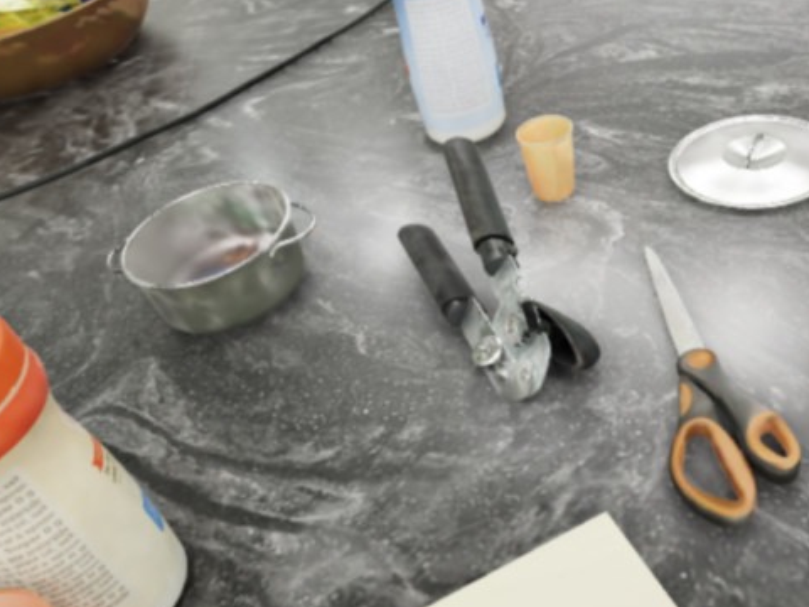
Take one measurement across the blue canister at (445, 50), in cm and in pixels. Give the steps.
Real size ≈ 7.3 cm
Edges: (404, 60), (492, 40)
Size in the image = √((492 - 404)² + (60 - 40)²) = 90 px
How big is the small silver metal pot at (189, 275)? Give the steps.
Real size ≈ 12.2 cm
Edges: (160, 314), (283, 191)
Size in the image = √((283 - 160)² + (314 - 191)²) = 174 px
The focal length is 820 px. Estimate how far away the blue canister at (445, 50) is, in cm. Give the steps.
Depth = focal length × real size / size in the image = 820 × 7.3 / 90 = 66.5 cm
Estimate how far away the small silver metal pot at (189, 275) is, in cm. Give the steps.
Depth = focal length × real size / size in the image = 820 × 12.2 / 174 = 57.5 cm
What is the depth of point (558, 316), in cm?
47.7
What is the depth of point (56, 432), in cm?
34.5
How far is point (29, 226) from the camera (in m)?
0.744
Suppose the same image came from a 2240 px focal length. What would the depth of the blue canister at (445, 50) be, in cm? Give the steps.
Depth = focal length × real size / size in the image = 2240 × 7.3 / 90 = 181.7 cm
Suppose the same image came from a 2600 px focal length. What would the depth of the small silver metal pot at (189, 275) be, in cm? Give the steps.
Depth = focal length × real size / size in the image = 2600 × 12.2 / 174 = 182.3 cm
